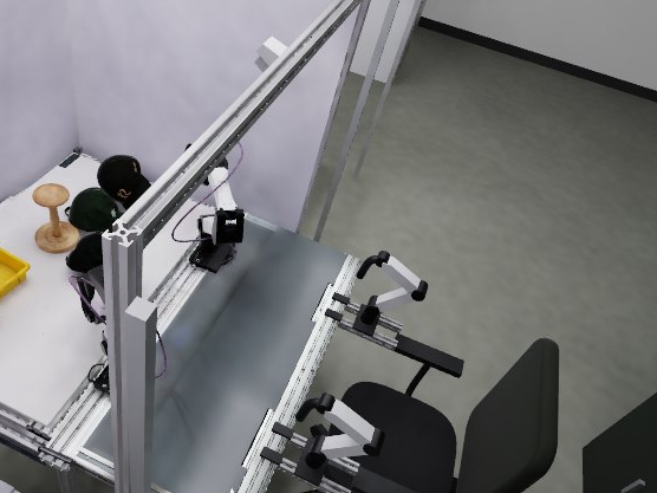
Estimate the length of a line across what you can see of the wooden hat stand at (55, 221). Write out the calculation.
True span: about 25.4 cm
Edge pixels: (53, 183), (57, 253)
Apparent span = sqrt((57 - 53)^2 + (253 - 183)^2) = 70 px
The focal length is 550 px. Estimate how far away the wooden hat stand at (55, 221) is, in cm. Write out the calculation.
Distance from the camera = focal length * true span / apparent span = 550 * 25.4 / 70 = 199.6 cm
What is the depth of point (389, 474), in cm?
192.8
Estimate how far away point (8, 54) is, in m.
1.838
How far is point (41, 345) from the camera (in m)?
1.734
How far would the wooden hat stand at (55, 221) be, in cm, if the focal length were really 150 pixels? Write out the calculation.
Distance from the camera = focal length * true span / apparent span = 150 * 25.4 / 70 = 54.4 cm
